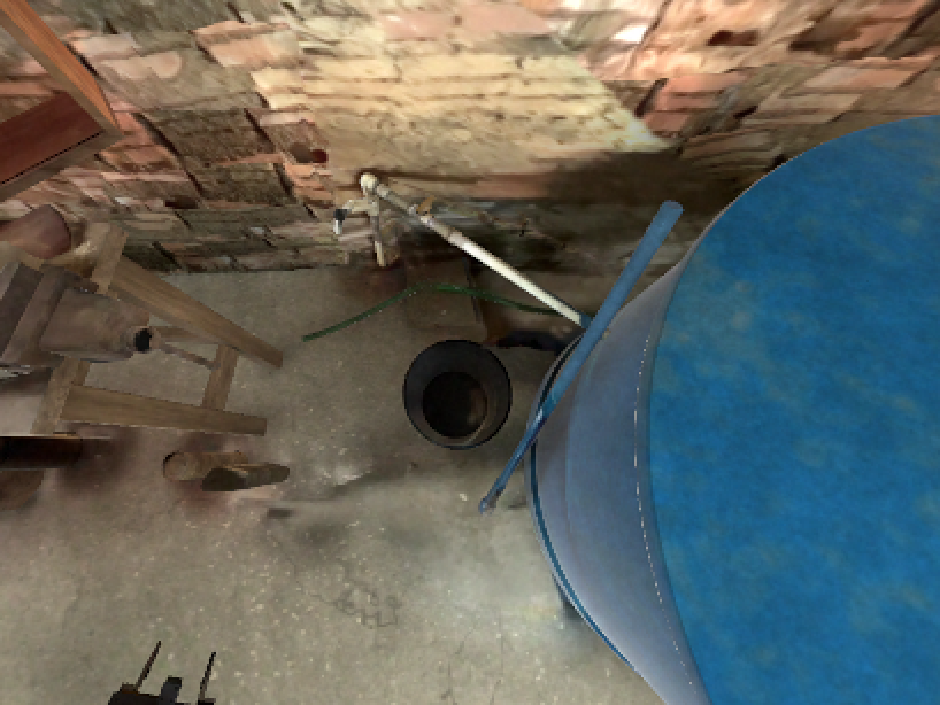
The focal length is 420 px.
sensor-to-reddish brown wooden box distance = 57.2 cm
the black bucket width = 24.9 cm
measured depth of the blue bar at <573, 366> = 64.3 cm
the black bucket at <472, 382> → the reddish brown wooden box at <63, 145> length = 98.9 cm
